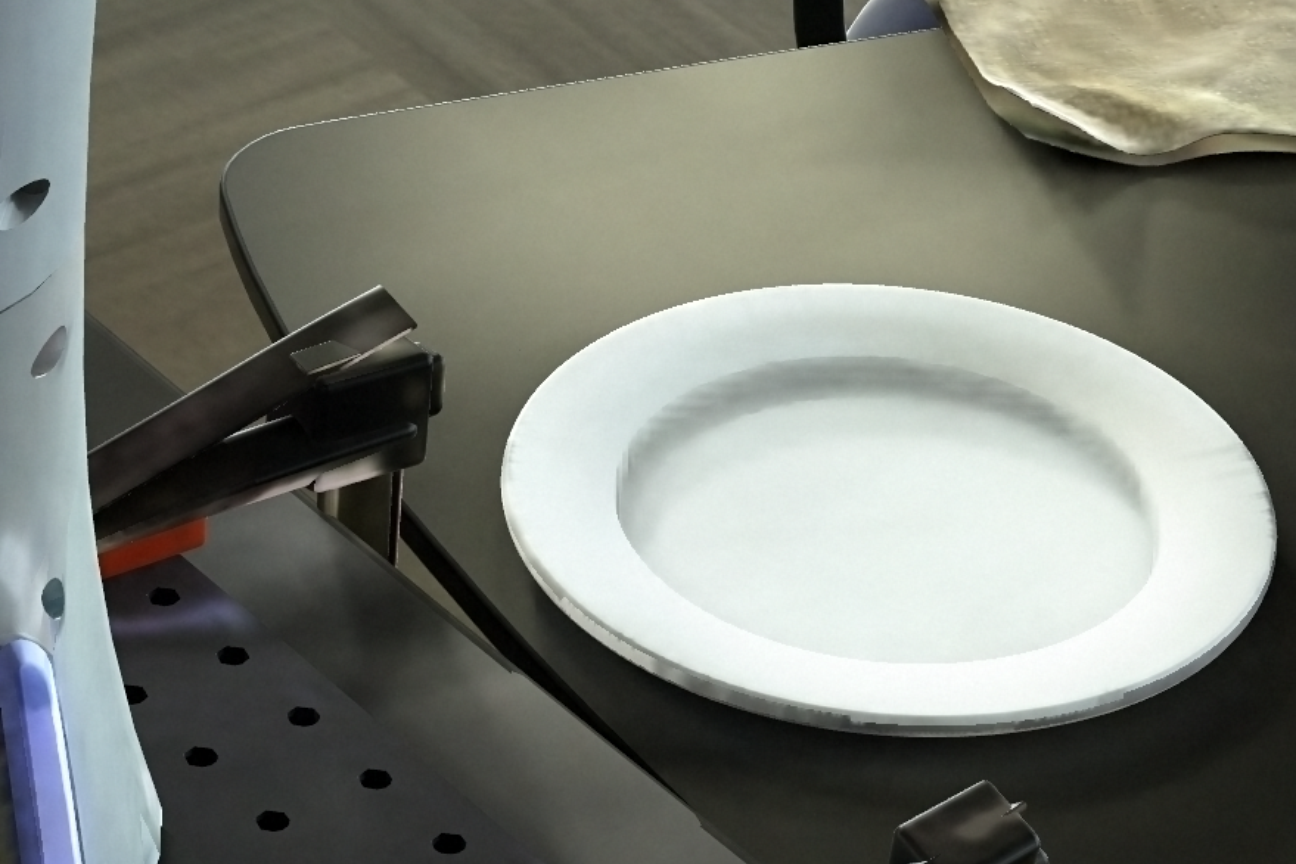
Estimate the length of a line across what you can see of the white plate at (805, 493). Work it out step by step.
Physical size ≈ 19.3 cm
Edges: (501, 472), (1276, 549)
Apparent size = √((1276 - 501)² + (549 - 472)²) = 779 px
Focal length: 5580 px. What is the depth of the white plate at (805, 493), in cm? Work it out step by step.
Distance from the camera = focal length · physical size / apparent size = 5580 · 19.3 / 779 = 138.2 cm
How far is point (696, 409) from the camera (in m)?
1.429
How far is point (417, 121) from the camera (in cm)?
154.7
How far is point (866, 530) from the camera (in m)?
1.391
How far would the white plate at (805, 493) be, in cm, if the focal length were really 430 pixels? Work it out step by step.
Distance from the camera = focal length · physical size / apparent size = 430 · 19.3 / 779 = 10.7 cm
